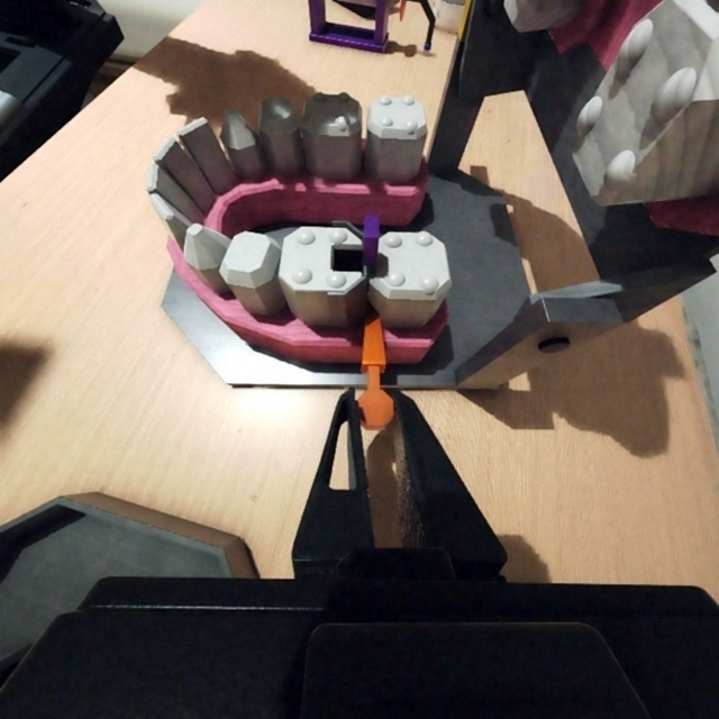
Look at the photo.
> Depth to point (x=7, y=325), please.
0.169 metres
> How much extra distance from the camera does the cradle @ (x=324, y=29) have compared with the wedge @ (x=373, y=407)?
0.208 metres
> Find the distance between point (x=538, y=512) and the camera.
0.142 metres
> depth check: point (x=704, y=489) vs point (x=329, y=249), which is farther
Point (x=704, y=489)
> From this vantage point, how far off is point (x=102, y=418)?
0.151 metres
